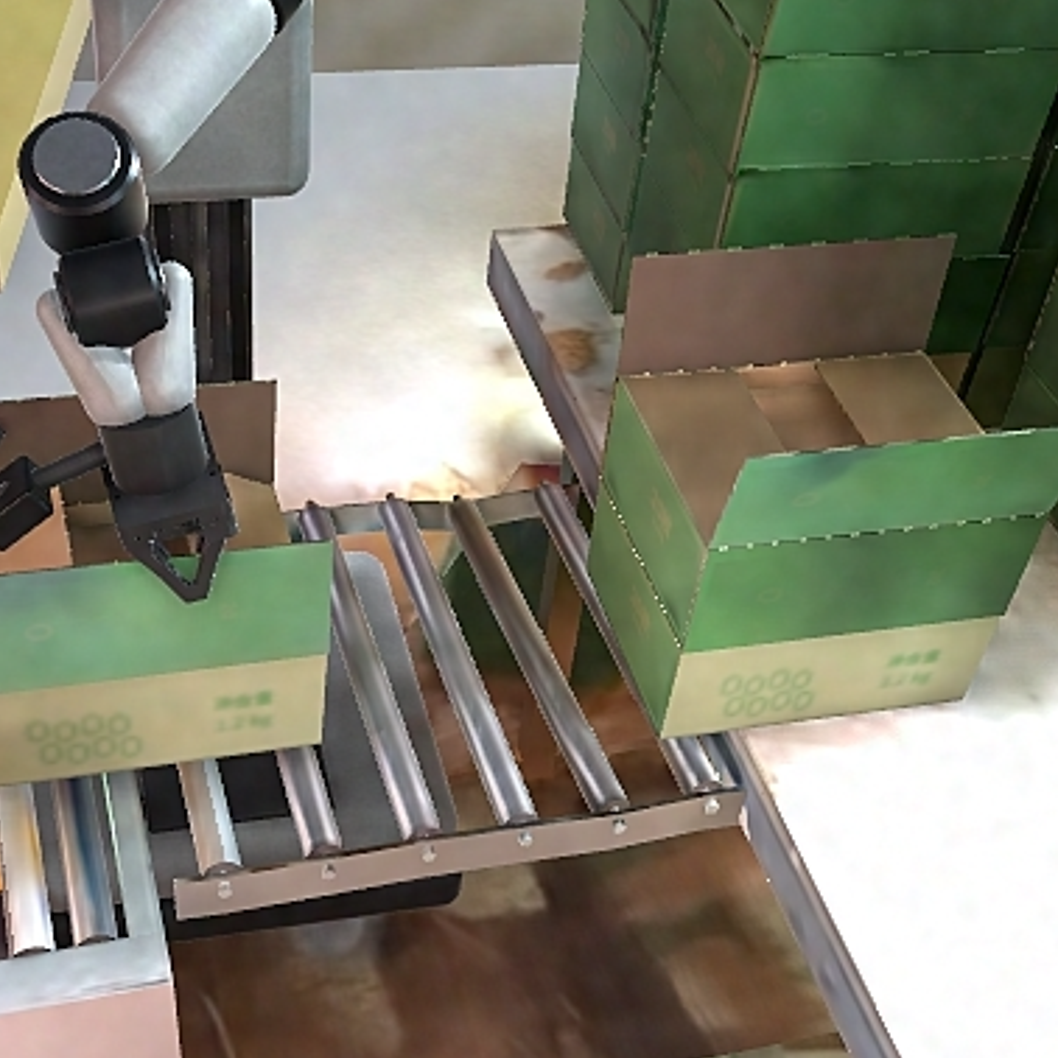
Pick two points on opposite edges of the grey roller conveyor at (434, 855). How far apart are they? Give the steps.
True span ≈ 40.3 cm
Opposite edges: (176, 898), (743, 804)
Span in pixels = √((743 - 176)² + (898 - 804)²) = 575 px
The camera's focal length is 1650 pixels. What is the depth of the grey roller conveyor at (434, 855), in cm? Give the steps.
Distance = focal length · true span / span in pixels = 1650 · 40.3 / 575 = 115.6 cm
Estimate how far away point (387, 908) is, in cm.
184.9
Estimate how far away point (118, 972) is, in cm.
102.4
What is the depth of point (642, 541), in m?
1.14
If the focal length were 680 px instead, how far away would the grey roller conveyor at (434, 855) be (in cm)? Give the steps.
Distance = focal length · true span / span in pixels = 680 · 40.3 / 575 = 47.7 cm
